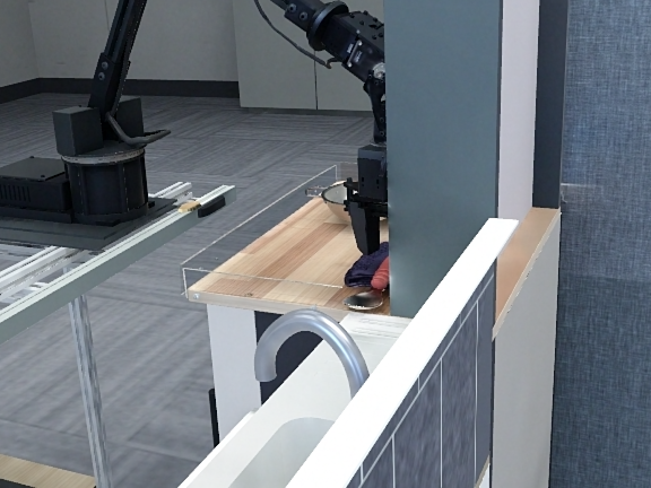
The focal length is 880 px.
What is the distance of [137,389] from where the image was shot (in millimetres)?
1898

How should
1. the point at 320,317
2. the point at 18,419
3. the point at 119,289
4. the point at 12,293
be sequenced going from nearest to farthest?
the point at 320,317 → the point at 12,293 → the point at 18,419 → the point at 119,289

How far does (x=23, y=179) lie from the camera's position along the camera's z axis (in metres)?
1.018

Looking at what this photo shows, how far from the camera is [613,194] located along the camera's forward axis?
3.514 ft

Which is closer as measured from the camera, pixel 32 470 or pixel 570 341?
pixel 570 341

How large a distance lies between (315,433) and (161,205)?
525 millimetres

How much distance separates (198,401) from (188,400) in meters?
0.023

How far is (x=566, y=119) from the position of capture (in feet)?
3.486

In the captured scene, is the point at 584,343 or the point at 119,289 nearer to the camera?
the point at 584,343

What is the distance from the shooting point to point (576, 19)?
3.352 ft

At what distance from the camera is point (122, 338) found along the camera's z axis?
7.033 feet

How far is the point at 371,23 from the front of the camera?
0.787m

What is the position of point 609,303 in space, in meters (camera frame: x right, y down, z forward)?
(0.354, 0.074, 1.116)

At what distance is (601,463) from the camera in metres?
1.193

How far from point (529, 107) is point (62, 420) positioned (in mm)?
1230

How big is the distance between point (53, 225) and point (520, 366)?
1.769ft

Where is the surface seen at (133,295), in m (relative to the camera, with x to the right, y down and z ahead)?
(-0.525, 0.141, 2.400)
